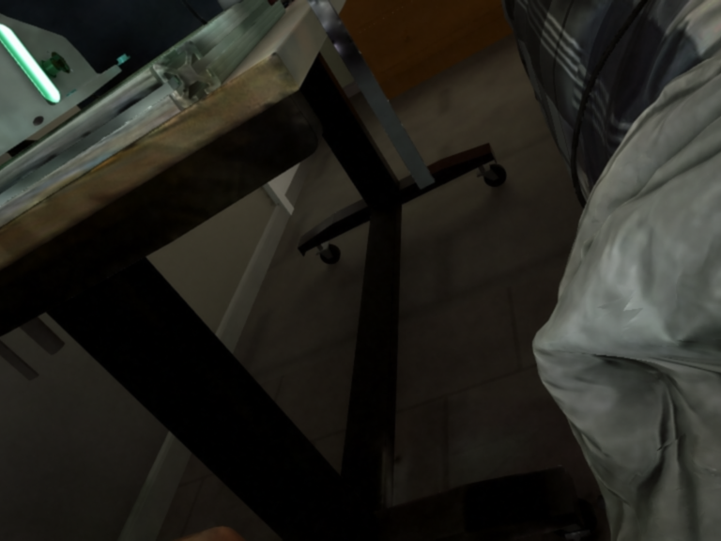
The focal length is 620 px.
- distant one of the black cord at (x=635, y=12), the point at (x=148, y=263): The point at (x=148, y=263).
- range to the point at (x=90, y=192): 532 millimeters.
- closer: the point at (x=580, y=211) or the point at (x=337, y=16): The point at (x=337, y=16).
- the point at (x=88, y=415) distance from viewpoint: 1324 millimeters.
